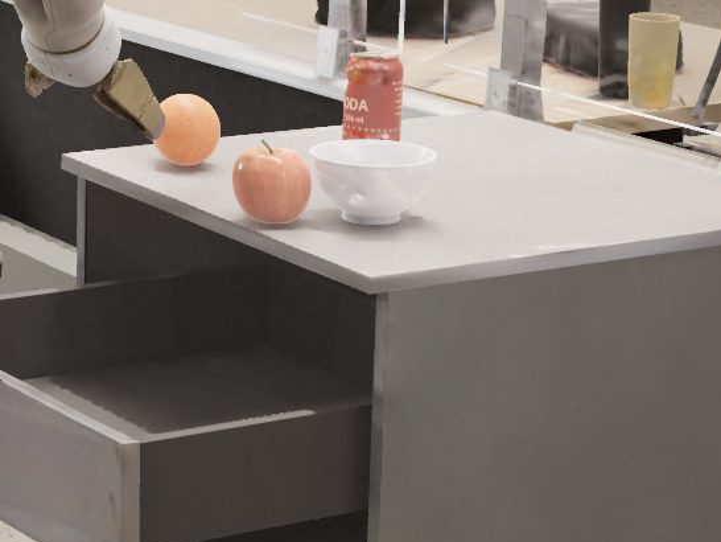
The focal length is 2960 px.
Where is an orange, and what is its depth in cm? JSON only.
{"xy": [200, 123], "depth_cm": 320.1}
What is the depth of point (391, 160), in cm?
307.2
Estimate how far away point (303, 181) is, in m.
2.978
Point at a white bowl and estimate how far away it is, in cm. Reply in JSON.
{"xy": [343, 167], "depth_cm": 296.1}
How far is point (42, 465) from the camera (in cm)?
281.0
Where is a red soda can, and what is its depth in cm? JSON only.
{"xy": [366, 95], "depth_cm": 324.7}
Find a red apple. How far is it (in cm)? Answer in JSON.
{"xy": [266, 171], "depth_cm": 296.2}
